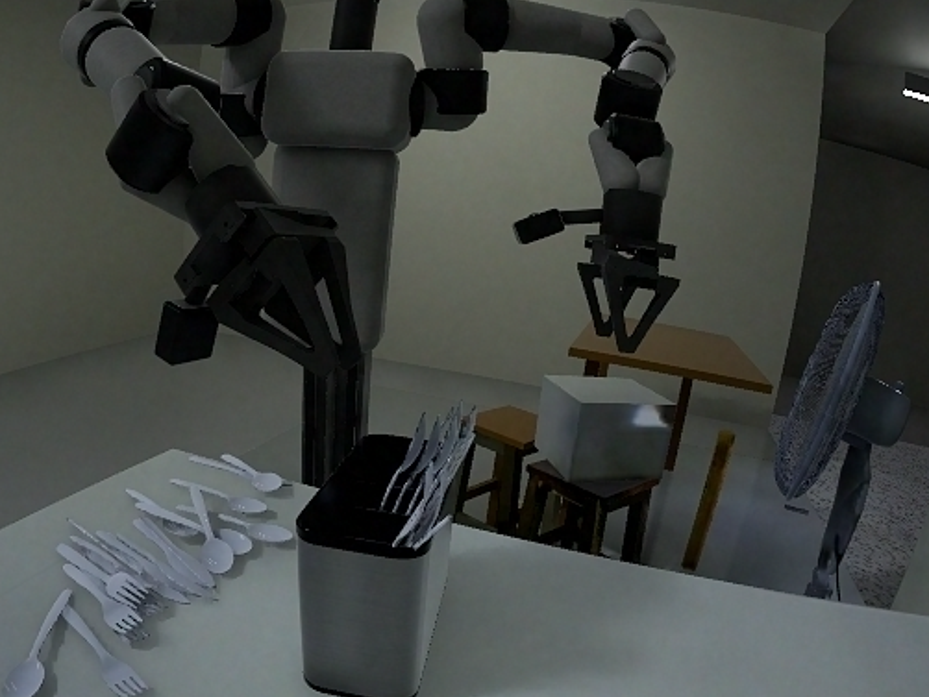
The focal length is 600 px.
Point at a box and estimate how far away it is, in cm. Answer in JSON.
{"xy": [615, 427], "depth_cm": 149.8}
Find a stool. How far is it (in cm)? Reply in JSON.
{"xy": [587, 520], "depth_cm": 148.5}
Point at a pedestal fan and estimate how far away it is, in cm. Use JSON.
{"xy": [881, 413], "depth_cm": 103.9}
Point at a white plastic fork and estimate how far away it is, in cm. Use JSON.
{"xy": [115, 672], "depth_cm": 35.2}
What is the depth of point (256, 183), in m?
0.335
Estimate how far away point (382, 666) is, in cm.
36.6
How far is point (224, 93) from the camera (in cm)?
69.7
